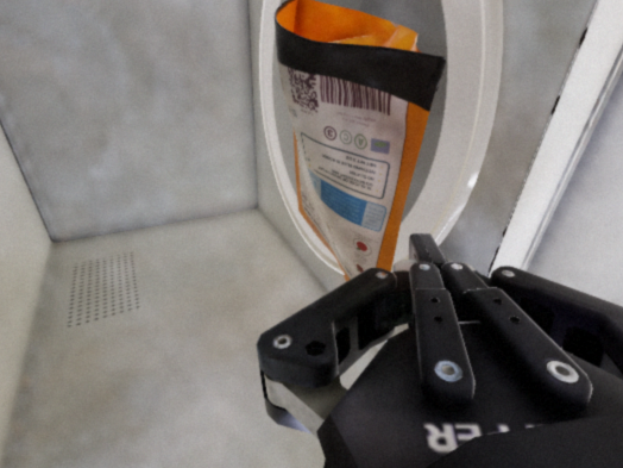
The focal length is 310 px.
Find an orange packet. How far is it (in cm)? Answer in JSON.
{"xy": [376, 131], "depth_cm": 15.0}
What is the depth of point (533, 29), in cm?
11.3
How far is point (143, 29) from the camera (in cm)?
28.8
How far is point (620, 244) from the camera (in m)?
0.149
